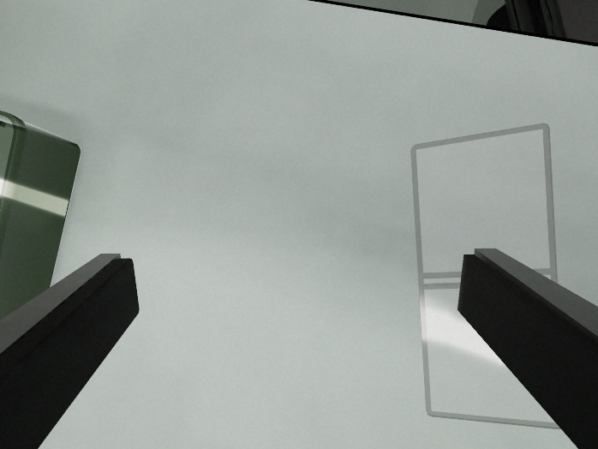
Operator: Need the left-right offset of the point at (349, 6) wrt the fingertips. (Unit: millimeters)
Robot: Right 23 mm
Operator: My hand camera: how far up or down to the point at (349, 6) from my aim? (Unit: millimeters)
Robot: Up 75 mm
Operator: How far in front of the tool tip does the point at (349, 6) sit along the gripper's pointing direction, ignoring sideways offset? (Unit: millimeters)
Robot: About 110 mm
